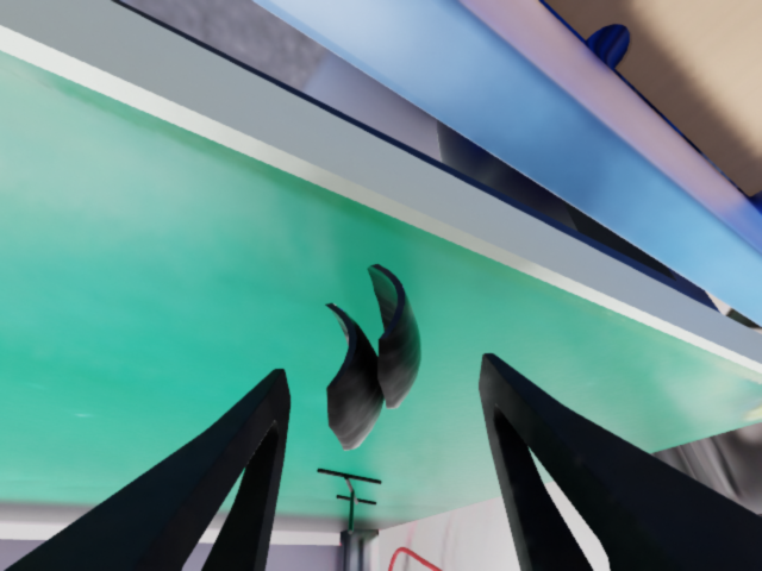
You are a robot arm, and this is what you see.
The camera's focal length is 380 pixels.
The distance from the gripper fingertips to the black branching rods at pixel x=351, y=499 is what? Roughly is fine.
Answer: approx. 11 inches
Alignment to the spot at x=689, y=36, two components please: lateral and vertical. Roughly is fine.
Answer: right 6 inches, up 4 inches
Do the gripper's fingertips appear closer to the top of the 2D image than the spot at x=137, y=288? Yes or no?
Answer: no
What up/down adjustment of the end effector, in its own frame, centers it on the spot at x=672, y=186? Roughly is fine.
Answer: up 2 inches
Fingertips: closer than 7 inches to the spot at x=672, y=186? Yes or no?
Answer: yes
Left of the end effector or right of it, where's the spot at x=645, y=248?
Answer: right
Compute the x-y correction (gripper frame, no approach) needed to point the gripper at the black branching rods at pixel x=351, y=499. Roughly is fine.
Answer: left 1 inch, down 10 inches
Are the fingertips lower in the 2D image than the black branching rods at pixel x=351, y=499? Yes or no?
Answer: no
